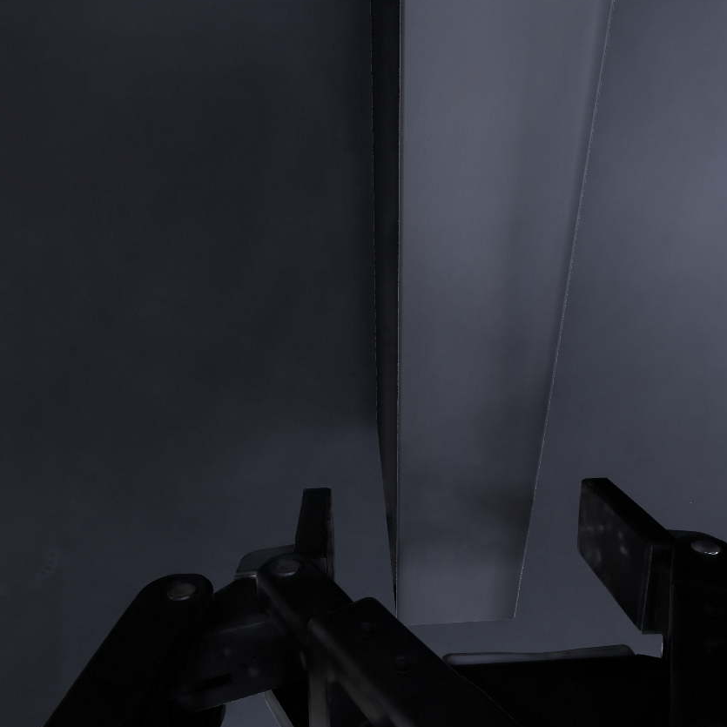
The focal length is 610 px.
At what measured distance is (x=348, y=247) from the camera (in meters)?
0.21

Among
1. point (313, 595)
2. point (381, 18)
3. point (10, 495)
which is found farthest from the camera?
point (10, 495)

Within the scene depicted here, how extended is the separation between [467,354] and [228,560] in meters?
0.20

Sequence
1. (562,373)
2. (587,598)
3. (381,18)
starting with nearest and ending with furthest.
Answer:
(381,18), (562,373), (587,598)

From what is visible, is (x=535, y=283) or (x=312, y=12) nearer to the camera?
(x=535, y=283)

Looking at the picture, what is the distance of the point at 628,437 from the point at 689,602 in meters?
0.18

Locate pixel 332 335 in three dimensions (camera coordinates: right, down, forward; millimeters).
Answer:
(-12, -10, 231)

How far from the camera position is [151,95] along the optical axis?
0.19m

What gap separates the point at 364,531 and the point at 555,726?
206 millimetres

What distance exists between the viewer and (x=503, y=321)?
0.12 meters

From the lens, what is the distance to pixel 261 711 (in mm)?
346

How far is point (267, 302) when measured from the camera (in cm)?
22.3

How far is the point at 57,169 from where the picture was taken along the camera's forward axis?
0.20 meters

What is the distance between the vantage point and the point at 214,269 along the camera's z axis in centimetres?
21.6

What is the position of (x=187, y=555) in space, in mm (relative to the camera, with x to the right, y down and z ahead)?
(-82, 90, 284)

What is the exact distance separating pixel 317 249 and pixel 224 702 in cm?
14.7

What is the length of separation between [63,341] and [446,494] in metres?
0.16

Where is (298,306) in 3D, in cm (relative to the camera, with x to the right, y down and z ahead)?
(-2.4, -2.1, 22.5)

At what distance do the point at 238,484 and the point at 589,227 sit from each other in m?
0.17

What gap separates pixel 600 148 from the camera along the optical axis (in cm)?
20.1

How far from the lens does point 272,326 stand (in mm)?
228

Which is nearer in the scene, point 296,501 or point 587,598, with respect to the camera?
point 296,501

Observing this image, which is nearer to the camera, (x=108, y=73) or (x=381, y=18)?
(x=381, y=18)
